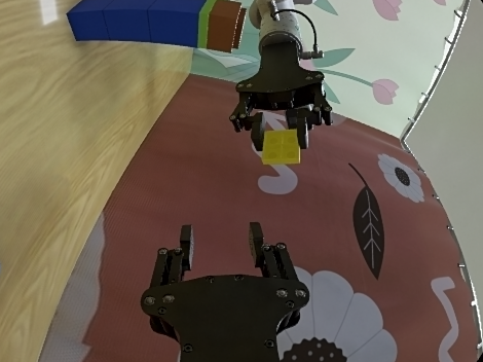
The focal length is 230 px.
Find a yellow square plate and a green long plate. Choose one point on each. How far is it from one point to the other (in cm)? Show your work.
Yellow square plate: pixel (277, 145), depth ≈ 18.7 cm
Green long plate: pixel (202, 16), depth ≈ 13.0 cm
Gap in the image plane ≈ 10.3 cm
Depth gap = 18.7 - 13.0 = 5.7 cm
Straight-line distance = √(gap in the image plane² + depth gap²) = √(10.3² + 5.7²) = 11.8 cm
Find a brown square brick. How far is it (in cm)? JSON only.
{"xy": [227, 34], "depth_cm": 14.1}
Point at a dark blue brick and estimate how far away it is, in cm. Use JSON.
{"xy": [166, 28], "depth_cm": 14.3}
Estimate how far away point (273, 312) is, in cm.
9.6
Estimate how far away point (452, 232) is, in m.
0.383
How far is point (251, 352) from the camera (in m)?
0.078
